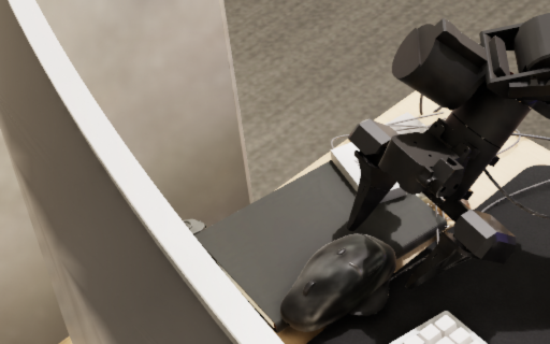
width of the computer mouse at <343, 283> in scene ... 7.0 centimeters
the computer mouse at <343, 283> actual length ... 11.2 centimeters
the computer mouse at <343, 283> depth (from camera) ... 103.1 centimeters
